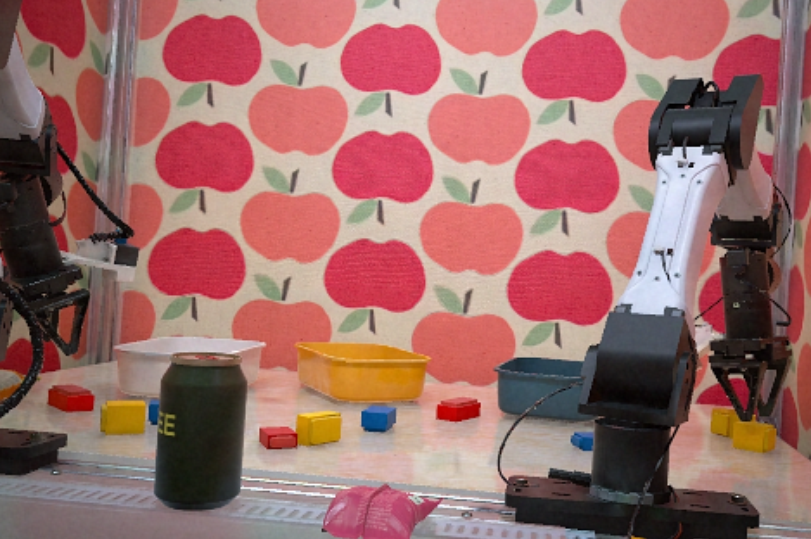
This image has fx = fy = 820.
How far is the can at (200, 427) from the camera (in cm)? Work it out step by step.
True size ≈ 12.1 cm
Opposite edges: (196, 511), (205, 352)
Apparent size = sqrt((205 - 196)^2 + (511 - 352)^2) = 159 px
Distance = focal length * true size / apparent size = 820 * 12.1 / 159 = 62.4 cm
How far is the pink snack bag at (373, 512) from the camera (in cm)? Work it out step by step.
True size ≈ 7.0 cm
Opposite edges: (328, 505), (421, 520)
Apparent size = sqrt((421 - 328)^2 + (520 - 505)^2) = 94 px
Distance = focal length * true size / apparent size = 820 * 7.0 / 94 = 61.1 cm
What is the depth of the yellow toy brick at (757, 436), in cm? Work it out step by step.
True size ≈ 5.0 cm
Opposite edges: (733, 435), (776, 438)
Apparent size = sqrt((776 - 733)^2 + (438 - 435)^2) = 43 px
Distance = focal length * true size / apparent size = 820 * 5.0 / 43 = 95.3 cm
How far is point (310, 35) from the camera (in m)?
1.549
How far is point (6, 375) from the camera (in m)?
1.073
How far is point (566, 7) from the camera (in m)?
1.507
